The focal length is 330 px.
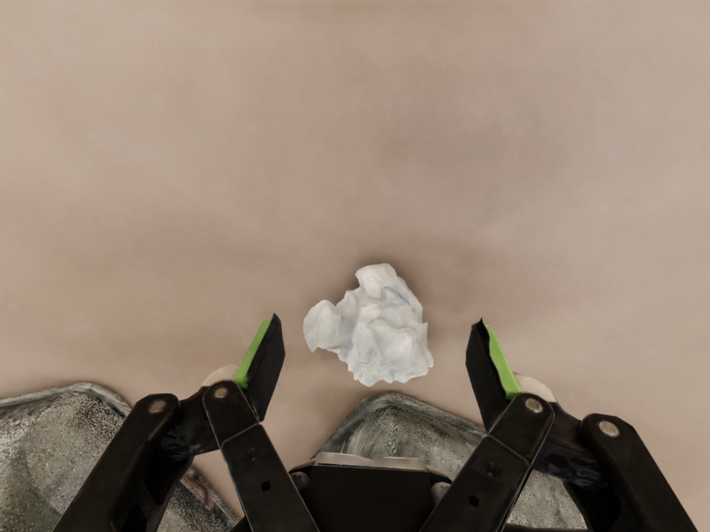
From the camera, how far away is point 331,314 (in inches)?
5.87

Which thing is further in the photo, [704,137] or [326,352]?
[326,352]

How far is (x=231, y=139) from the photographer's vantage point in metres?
0.14

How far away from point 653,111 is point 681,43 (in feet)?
0.07

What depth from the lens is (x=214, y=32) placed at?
12.5cm

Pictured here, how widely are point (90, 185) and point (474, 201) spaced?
18.5cm

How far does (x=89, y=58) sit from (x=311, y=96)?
0.303ft

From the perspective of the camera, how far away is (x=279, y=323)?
5.67 inches

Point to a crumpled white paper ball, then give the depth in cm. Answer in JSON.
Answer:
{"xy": [389, 316], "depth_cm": 14.1}

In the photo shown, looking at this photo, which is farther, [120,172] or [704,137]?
[120,172]

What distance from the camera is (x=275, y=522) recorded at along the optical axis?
2.83 inches

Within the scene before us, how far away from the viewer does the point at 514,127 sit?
0.433 ft

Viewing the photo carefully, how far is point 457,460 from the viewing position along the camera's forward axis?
7.55 inches

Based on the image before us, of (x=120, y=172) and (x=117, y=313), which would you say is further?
(x=117, y=313)

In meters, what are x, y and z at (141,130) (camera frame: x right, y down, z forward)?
(-0.095, -0.060, 0.145)

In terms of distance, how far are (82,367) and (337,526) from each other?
24.0 centimetres

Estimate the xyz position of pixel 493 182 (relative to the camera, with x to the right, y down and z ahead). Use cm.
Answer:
(6.1, -3.7, 14.3)

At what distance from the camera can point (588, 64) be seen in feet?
0.39
